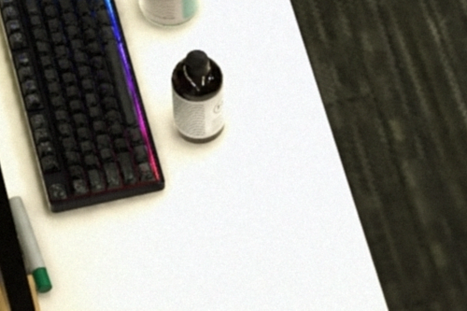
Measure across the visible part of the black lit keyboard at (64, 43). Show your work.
Physical size ≈ 13.5 cm
Endpoints: (11, 57), (123, 28)
Apparent size = √((123 − 11)² + (57 − 28)²) = 116 px
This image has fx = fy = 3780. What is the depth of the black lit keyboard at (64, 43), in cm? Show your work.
Distance from the camera = focal length × physical size / apparent size = 3780 × 13.5 / 116 = 439.9 cm
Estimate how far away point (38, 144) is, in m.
4.263
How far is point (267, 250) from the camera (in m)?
4.202
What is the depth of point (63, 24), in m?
4.353
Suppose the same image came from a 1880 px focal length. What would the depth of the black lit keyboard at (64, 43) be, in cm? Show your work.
Distance from the camera = focal length × physical size / apparent size = 1880 × 13.5 / 116 = 218.8 cm
